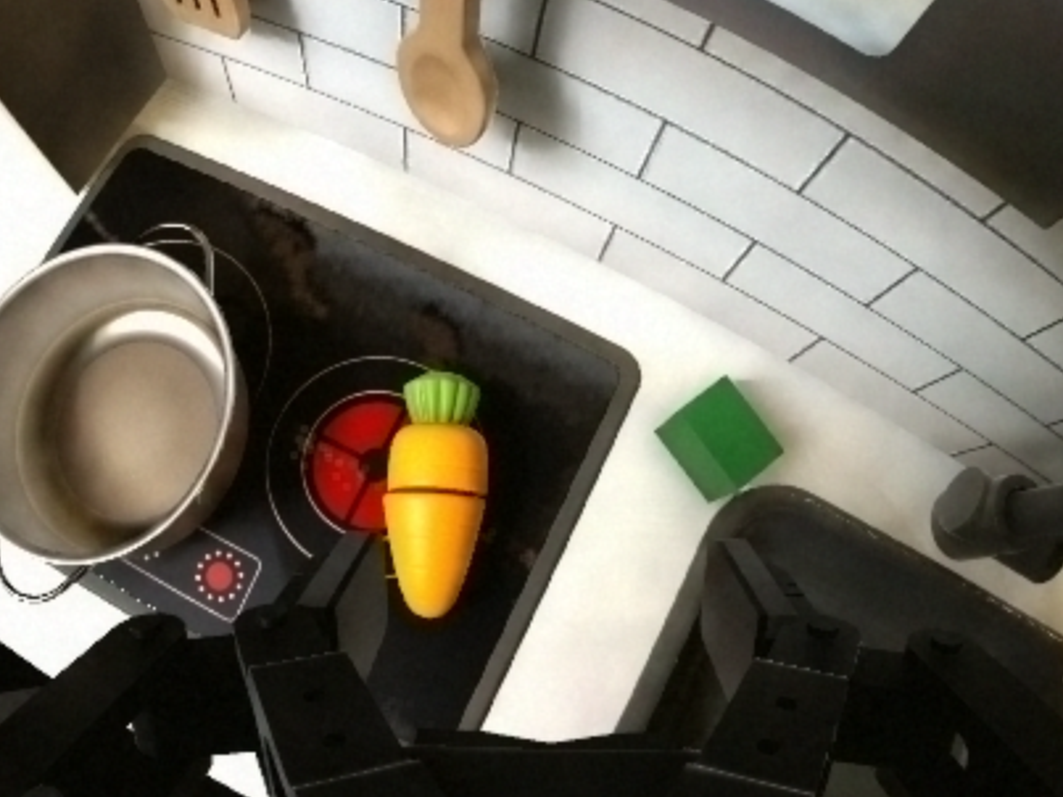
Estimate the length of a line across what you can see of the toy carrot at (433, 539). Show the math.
True size ≈ 4.7 cm
Endpoints: (433, 491), (433, 617)
Apparent size = 617 - 491 = 126 px
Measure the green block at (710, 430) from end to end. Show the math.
True size ≈ 3.8 cm
Endpoints: (688, 401), (749, 480)
Apparent size = √((749 - 688)² + (480 - 401)²) = 100 px
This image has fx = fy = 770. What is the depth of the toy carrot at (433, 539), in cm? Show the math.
Depth = focal length × true size / apparent size = 770 × 4.7 / 126 = 28.7 cm
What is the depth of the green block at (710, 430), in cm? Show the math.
Depth = focal length × true size / apparent size = 770 × 3.8 / 100 = 29.3 cm
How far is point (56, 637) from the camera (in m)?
0.272
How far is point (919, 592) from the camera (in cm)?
35.1
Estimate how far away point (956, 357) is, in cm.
27.5
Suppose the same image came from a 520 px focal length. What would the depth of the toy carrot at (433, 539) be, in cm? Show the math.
Depth = focal length × true size / apparent size = 520 × 4.7 / 126 = 19.4 cm
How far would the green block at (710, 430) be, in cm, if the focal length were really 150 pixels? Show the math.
Depth = focal length × true size / apparent size = 150 × 3.8 / 100 = 5.7 cm
